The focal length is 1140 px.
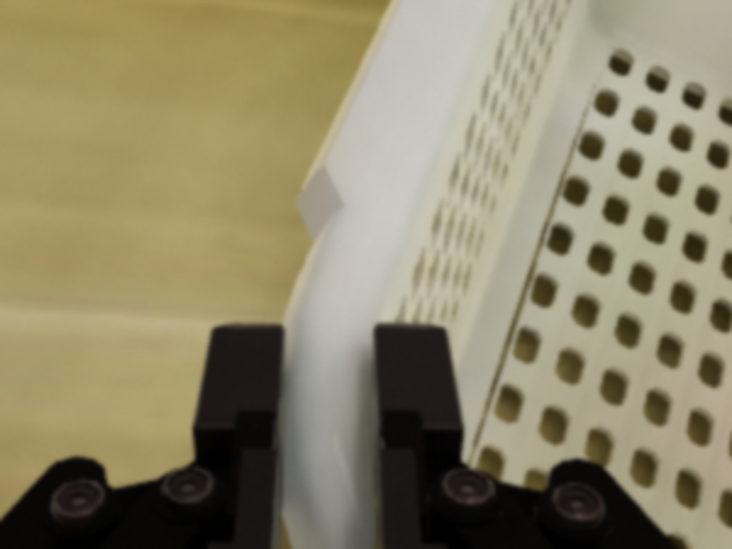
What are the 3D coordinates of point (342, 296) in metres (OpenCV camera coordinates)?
(-0.003, 0.003, 0.136)

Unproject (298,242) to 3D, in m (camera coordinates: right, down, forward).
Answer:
(-0.016, -0.007, 0.265)

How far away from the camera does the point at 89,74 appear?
276 millimetres

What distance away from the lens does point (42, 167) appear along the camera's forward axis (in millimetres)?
258

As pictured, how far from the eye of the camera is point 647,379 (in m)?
0.260

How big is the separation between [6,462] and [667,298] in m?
0.154

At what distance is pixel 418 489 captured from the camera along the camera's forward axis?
4.17 inches

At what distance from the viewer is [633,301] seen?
270 mm

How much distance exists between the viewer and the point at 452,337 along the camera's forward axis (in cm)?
22.2

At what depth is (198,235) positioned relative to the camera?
25.9cm

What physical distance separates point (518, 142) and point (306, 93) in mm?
65

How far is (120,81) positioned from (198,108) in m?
0.020

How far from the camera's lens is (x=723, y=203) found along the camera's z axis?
29.3 cm

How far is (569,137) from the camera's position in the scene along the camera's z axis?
290mm

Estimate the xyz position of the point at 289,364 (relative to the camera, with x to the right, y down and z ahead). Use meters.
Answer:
(-0.009, 0.011, 0.134)
